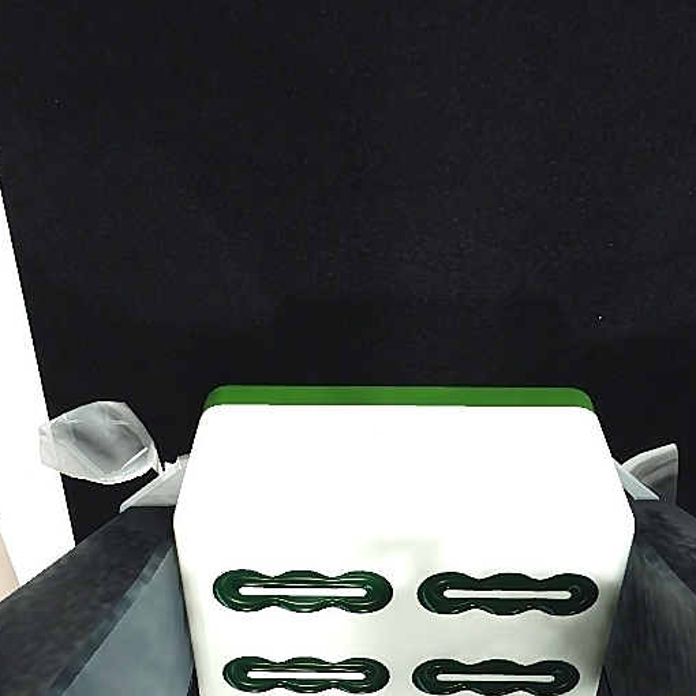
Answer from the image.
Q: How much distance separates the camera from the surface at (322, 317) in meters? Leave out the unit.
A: 0.137
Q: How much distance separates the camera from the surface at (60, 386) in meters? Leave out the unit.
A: 0.144
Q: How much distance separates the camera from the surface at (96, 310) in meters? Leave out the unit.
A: 0.136
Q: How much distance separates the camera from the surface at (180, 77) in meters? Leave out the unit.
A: 0.116
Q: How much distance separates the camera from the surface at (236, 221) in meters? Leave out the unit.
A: 0.128
